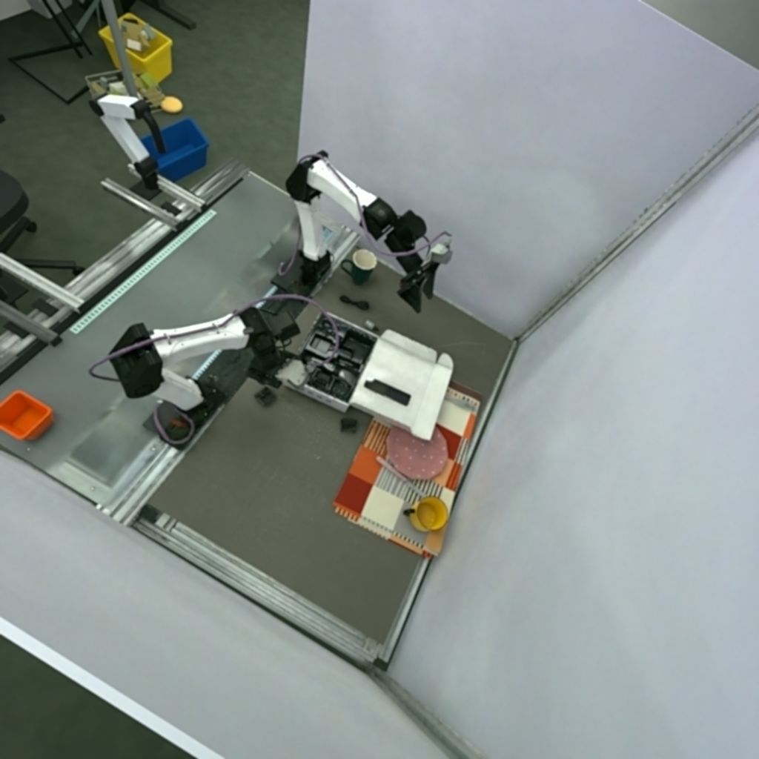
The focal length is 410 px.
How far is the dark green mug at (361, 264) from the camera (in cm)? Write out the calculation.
Actual size: about 11.0 cm
Edge pixels: (349, 274), (374, 255)
Size in pixels = sqrt((374 - 349)^2 + (274 - 255)^2) = 31 px
Distance from the camera = focal length * actual size / size in pixels = 410 * 11.0 / 31 = 145.5 cm
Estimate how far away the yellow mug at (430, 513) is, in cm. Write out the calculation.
Actual size: about 11.1 cm
Edge pixels: (412, 524), (445, 505)
Size in pixels = sqrt((445 - 412)^2 + (524 - 505)^2) = 38 px
Distance from the camera = focal length * actual size / size in pixels = 410 * 11.1 / 38 = 119.8 cm
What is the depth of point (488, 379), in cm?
146.1
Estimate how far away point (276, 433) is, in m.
1.20
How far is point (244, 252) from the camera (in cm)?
143.2
